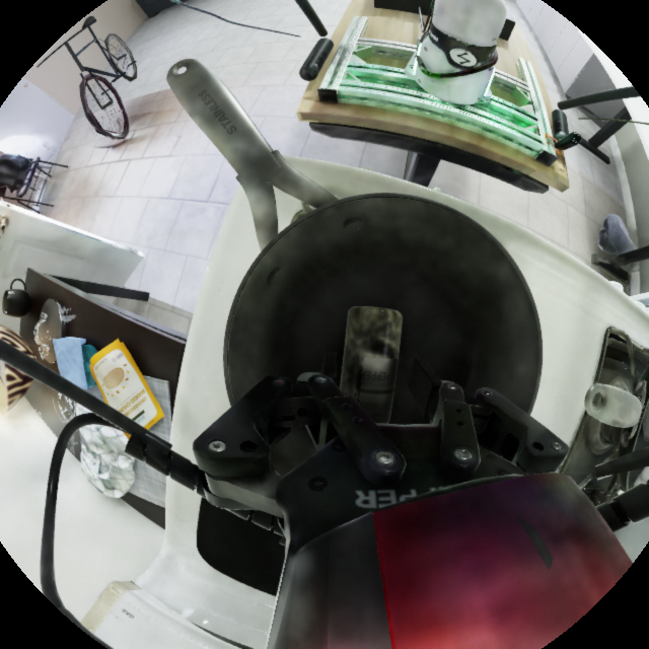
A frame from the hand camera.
how much further is the orange packet at pixel (138, 401) than the stovetop at pixel (613, 330) from the cam
247 mm
What's the distance from my viewpoint to the blue cloth at pixel (72, 346)?
455 mm
How much deeper does the point at (326, 175) sit in the image than the point at (294, 326)?
35 mm
Which sits closer to the camera, the point at (195, 529) or the point at (333, 305), in this frame?
The point at (333, 305)
Please tell me the depth of the point at (419, 267) as seen from the camera.
190 mm
